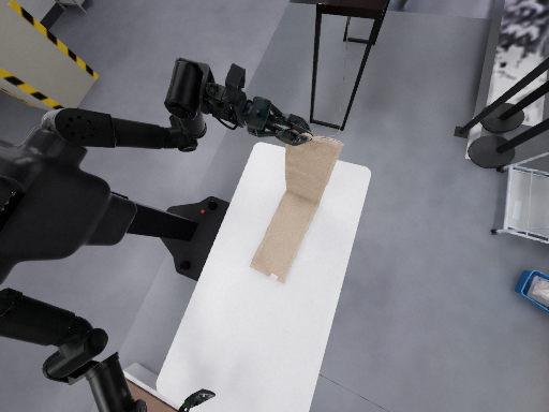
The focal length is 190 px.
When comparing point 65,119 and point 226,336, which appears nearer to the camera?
point 65,119

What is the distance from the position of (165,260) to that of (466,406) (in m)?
2.415

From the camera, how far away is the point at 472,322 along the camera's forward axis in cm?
129.4

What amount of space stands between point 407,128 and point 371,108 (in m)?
0.378

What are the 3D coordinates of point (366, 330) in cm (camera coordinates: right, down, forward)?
(67.0, 91.3, 136.7)

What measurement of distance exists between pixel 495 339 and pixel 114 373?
6.962ft

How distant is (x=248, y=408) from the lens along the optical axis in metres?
0.703

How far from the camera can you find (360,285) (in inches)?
56.92

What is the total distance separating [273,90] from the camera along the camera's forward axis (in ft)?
6.702

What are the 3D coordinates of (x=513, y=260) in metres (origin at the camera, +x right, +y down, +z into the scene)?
(1.724, 0.391, 1.352)

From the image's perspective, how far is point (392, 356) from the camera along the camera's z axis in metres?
1.307

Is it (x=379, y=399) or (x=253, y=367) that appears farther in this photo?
(x=379, y=399)

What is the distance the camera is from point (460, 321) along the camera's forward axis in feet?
4.280

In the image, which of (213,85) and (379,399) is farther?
(379,399)

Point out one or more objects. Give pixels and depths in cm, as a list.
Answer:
- brown towel (278,251): 82.4 cm
- rack (524,188): 138.6 cm
- post (499,150): 149.5 cm
- blue bin (522,287): 124.0 cm

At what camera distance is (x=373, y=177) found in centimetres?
164.7

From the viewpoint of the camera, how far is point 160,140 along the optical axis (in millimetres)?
644

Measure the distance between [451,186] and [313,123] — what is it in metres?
1.296
